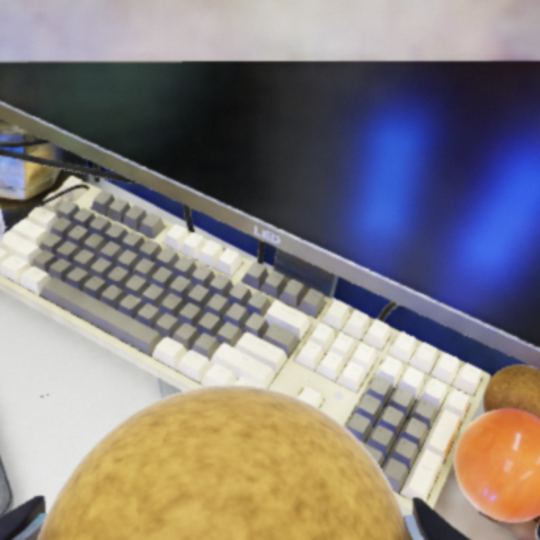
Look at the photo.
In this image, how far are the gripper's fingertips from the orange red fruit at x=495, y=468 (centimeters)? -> 36.4 cm
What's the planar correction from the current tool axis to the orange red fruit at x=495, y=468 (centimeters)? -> 14.5 cm to the right; 16.1 cm down
